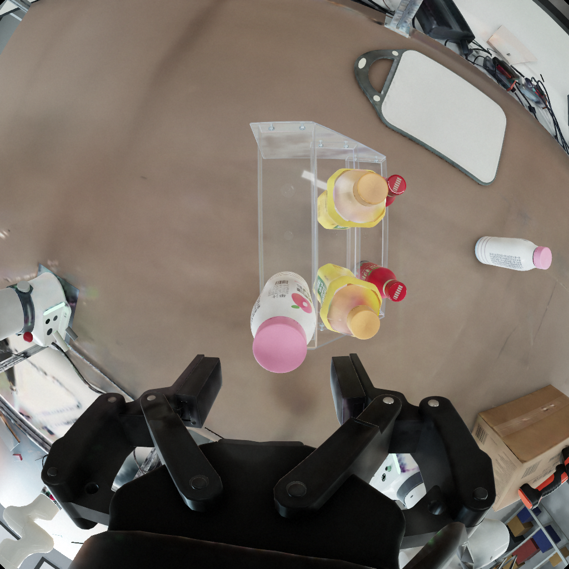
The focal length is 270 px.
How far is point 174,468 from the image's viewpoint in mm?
61

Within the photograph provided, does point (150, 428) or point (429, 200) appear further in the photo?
point (429, 200)

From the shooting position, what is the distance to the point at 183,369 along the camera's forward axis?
0.582 metres

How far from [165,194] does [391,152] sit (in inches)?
18.52

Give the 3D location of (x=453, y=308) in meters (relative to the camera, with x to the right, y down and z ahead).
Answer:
(0.380, 0.054, 0.535)

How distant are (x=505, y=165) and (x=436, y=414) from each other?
0.700 metres

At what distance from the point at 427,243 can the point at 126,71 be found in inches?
32.29

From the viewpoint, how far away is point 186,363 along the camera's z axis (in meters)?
0.578

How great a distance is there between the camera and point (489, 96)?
1.430 ft

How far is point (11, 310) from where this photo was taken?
390 millimetres

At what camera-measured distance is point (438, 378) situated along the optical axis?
56.6 centimetres

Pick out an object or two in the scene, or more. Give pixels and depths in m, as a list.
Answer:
- white bottle (506, 255): 0.397 m
- white cutting board (405, 103): 0.450 m

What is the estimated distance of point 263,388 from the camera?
58.2 centimetres

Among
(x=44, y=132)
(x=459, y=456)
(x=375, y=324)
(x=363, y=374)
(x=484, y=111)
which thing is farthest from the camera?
(x=44, y=132)

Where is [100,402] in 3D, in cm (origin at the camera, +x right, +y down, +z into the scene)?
(-8.0, 5.1, 9.3)

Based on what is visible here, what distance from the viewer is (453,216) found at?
1.641 ft

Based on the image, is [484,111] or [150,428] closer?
[150,428]

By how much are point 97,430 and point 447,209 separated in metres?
0.630
